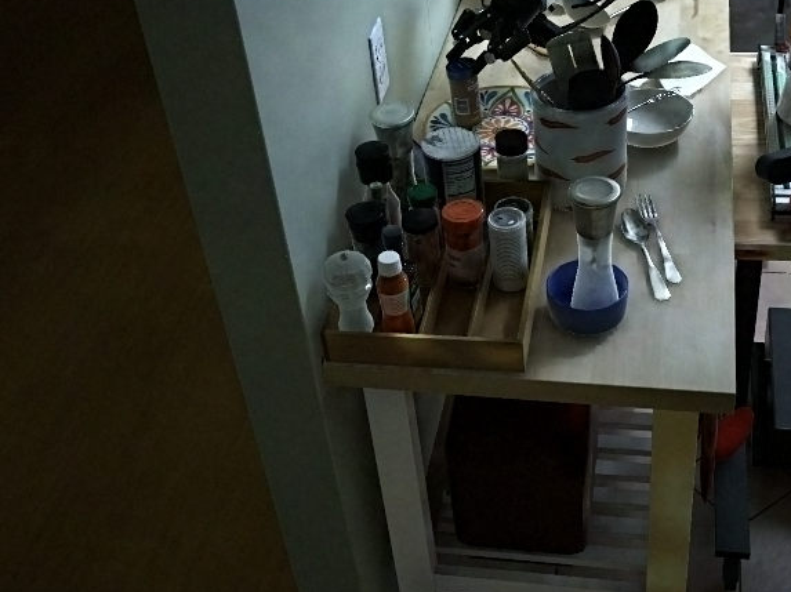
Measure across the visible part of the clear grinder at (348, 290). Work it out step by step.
Real size ≈ 5.4 cm
Edge pixels: (327, 292), (369, 290)
Size in pixels = √((369 - 327)² + (292 - 290)²) = 42 px
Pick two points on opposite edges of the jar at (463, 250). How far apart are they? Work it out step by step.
Real size ≈ 12.4 cm
Edge pixels: (461, 200), (465, 288)
Size in pixels = √((465 - 461)² + (288 - 200)²) = 88 px
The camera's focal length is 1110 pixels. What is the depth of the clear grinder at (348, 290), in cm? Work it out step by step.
Distance from the camera = focal length · real size / size in pixels = 1110 · 5.4 / 42 = 142.7 cm
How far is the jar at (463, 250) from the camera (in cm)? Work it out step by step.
Distance from the camera = focal length · real size / size in pixels = 1110 · 12.4 / 88 = 156.4 cm
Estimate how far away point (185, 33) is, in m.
1.157
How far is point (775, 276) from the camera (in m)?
2.930
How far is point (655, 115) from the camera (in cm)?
184.2
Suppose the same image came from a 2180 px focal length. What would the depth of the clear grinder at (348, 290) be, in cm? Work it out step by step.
Distance from the camera = focal length · real size / size in pixels = 2180 · 5.4 / 42 = 280.3 cm
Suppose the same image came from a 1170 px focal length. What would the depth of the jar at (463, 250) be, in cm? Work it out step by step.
Distance from the camera = focal length · real size / size in pixels = 1170 · 12.4 / 88 = 164.9 cm
